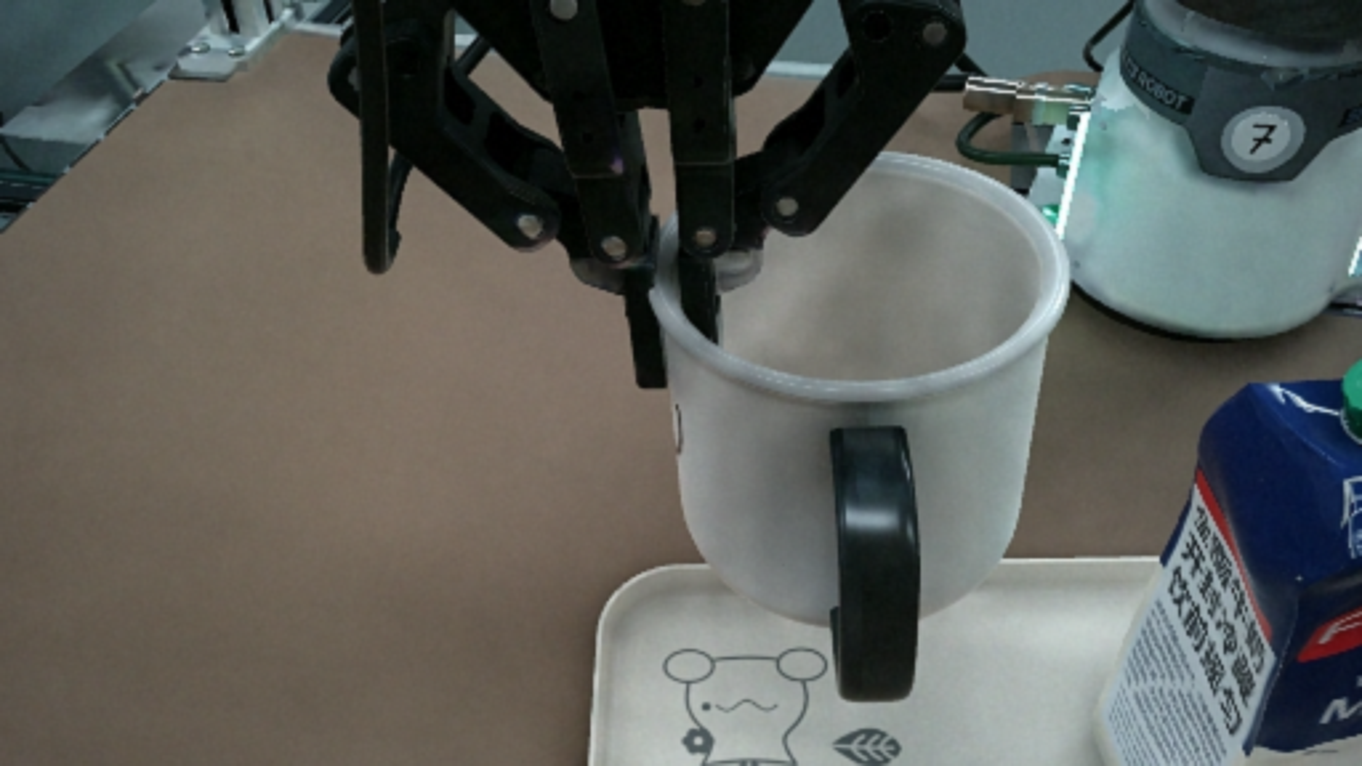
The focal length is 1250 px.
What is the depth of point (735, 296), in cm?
33.3
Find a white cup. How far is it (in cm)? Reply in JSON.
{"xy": [940, 315], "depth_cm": 33.7}
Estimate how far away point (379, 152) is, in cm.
23.4
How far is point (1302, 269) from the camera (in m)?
0.615
